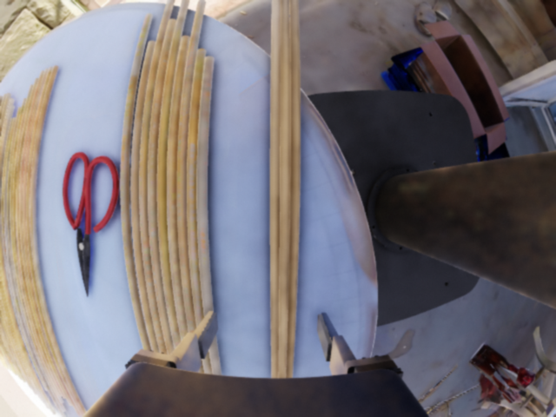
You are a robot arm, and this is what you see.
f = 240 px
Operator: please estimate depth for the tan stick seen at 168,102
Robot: 0.19 meters
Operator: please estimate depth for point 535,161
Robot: 0.13 meters
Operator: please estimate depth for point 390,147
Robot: 0.50 meters
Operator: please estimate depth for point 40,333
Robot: 0.20 meters
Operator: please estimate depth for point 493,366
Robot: 0.81 meters
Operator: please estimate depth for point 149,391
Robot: 0.08 meters
